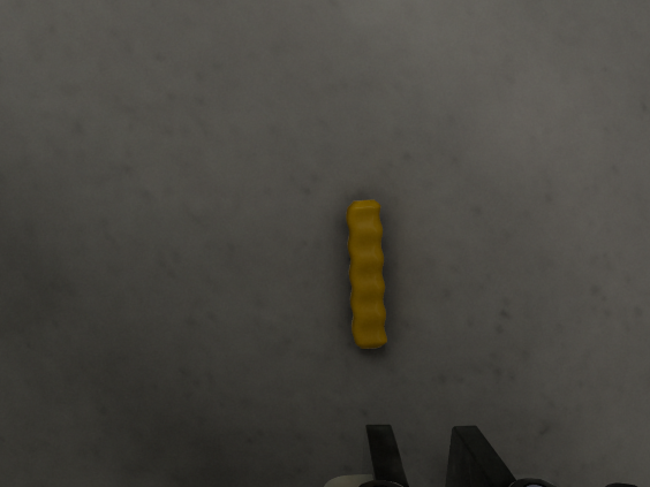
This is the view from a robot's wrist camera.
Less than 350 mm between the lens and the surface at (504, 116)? Yep.
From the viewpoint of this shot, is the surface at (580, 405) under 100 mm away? Nope.
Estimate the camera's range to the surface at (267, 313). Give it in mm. 212 mm.
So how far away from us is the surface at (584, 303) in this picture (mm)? 208 mm.
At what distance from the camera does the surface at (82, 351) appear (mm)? 216 mm.
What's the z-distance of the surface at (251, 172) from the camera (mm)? 207 mm.
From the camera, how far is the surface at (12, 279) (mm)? 213 mm.
